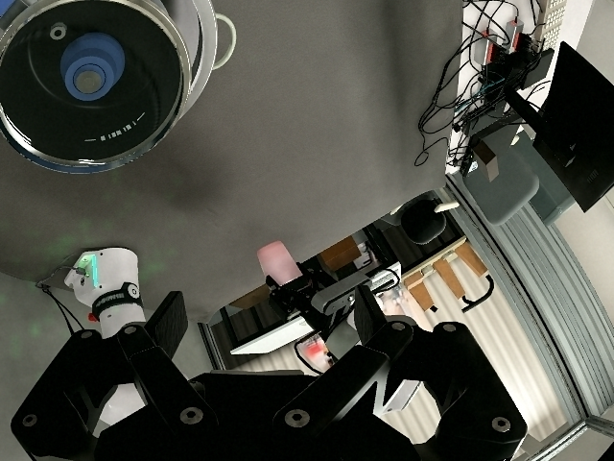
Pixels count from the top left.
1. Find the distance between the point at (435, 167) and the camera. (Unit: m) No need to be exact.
1.09 meters
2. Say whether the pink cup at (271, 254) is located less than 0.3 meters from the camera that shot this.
No
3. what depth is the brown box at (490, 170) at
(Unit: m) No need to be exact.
1.03 meters
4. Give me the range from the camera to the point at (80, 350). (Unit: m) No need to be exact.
0.09 meters
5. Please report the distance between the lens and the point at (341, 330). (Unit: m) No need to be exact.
0.52 meters
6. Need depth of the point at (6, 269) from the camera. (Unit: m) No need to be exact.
0.52 meters
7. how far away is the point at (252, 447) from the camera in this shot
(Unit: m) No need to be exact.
0.06 meters
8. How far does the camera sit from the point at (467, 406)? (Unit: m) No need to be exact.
0.07 meters
